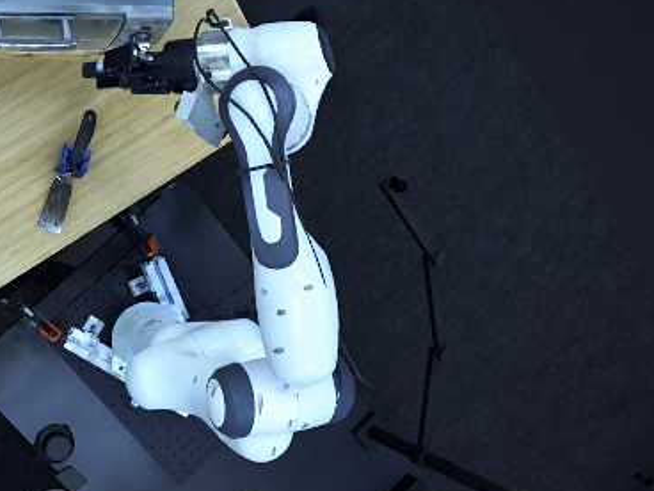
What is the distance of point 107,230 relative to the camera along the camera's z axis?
8.901ft

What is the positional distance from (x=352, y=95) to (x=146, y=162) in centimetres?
133.0

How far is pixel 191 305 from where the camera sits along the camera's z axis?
2.134 metres

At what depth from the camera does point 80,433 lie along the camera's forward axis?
206.1 centimetres

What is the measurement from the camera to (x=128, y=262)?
207.2cm

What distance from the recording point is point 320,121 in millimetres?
3064

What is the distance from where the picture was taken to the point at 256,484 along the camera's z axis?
7.337 feet

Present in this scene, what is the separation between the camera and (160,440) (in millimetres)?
2121

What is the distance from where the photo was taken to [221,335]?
172.4 centimetres

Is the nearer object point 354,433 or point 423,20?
point 354,433

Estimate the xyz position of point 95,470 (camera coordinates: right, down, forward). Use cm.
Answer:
(-47.9, 46.5, 207.8)

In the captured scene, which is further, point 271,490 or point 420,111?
point 420,111

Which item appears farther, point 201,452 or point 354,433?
point 354,433

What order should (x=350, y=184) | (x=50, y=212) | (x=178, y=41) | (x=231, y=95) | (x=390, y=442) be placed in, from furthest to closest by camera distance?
(x=350, y=184)
(x=390, y=442)
(x=50, y=212)
(x=178, y=41)
(x=231, y=95)

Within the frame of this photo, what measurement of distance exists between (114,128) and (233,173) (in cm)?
111.2

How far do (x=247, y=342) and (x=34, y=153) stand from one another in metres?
0.507

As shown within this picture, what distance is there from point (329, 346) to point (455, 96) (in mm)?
2036

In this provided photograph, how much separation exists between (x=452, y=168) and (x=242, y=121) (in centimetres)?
204.1

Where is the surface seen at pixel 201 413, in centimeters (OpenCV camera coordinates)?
(-19.8, 26.5, 159.6)

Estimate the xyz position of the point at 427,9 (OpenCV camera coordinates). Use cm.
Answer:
(31.1, -73.1, 320.2)

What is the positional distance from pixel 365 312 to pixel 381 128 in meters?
0.566

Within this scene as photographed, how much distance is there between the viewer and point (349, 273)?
10.272ft

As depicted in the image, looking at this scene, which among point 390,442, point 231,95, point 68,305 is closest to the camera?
point 231,95
